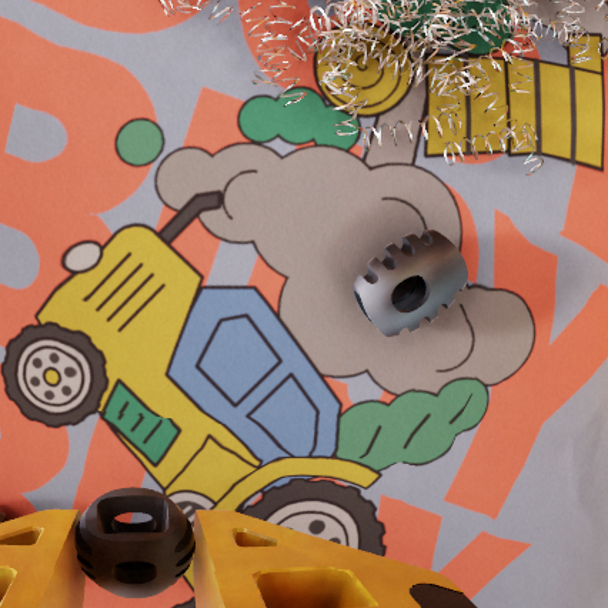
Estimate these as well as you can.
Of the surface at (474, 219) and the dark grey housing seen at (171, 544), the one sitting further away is the surface at (474, 219).
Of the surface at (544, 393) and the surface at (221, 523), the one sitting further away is the surface at (544, 393).
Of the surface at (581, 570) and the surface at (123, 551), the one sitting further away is the surface at (581, 570).
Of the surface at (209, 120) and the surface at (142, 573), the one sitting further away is the surface at (209, 120).
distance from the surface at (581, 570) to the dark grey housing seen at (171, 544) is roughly 12.8 cm
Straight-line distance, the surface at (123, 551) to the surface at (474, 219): 9.2 cm.
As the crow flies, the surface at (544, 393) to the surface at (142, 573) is 9.8 cm.
